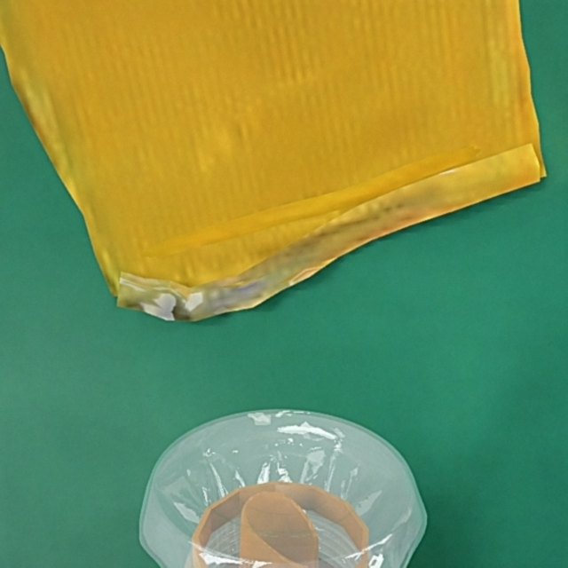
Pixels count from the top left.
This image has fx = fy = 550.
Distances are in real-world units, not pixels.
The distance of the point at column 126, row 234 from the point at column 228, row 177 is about 31 mm.
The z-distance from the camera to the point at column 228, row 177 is 143 mm.
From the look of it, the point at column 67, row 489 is 167 mm from the camera.
